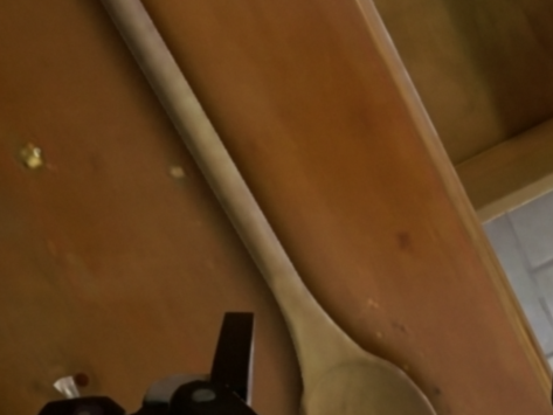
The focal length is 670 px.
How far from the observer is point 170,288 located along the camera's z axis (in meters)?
0.296

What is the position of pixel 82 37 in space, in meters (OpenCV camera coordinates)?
(-0.079, -0.069, 0.274)

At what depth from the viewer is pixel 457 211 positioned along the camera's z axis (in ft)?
0.935

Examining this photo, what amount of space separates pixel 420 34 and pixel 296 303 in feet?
1.024

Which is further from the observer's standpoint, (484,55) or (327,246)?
(484,55)

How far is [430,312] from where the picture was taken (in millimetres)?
295

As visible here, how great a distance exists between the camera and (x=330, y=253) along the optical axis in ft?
0.952

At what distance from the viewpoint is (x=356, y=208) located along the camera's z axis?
11.25 inches

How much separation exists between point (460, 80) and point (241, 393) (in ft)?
1.471

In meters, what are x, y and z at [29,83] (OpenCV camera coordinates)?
(-0.102, -0.051, 0.278)

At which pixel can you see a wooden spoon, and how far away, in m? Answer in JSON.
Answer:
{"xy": [347, 414], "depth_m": 0.297}

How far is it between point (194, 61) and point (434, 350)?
0.533ft

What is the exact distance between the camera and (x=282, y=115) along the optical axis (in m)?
0.278

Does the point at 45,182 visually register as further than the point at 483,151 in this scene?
No

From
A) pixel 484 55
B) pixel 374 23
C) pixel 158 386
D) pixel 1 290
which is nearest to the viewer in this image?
pixel 158 386

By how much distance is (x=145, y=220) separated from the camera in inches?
11.39

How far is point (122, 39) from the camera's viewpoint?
10.76 inches

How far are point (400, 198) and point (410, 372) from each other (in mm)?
79
